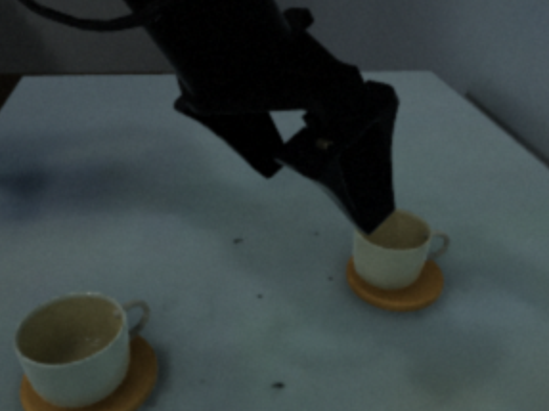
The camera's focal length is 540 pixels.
How far from the camera would you say the wooden coaster at (404,299) is? Measure in centimeters. -> About 37.3 centimetres
At what distance from the camera does pixel (167,274) appear? Measure in centimeters. -> About 40.5 centimetres
Relative to the camera, is pixel (21,192) nearer than pixel (337,188)? Answer yes or no. -> No
How far from the camera would you say pixel (272,88) is? Measure in centimeters. -> About 22.4 centimetres
How far is pixel (276,31) from me, looking through this camera? Measure in centimeters. -> About 24.1 centimetres
At what distance from the camera does pixel (360,8) appear? Measure in centimeters. -> About 118.2 centimetres
